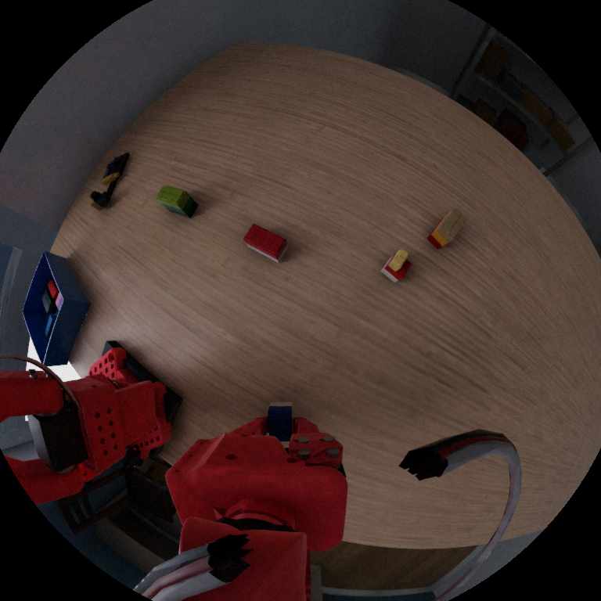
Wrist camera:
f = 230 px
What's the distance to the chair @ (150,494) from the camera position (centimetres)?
About 55.3 cm.

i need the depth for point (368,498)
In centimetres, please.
About 16.4 cm.

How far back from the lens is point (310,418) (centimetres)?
About 17.7 cm.

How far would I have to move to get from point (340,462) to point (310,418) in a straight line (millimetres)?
About 116 mm.

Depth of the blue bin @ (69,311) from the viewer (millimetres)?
About 162 mm.

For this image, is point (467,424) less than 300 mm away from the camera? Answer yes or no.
Yes.

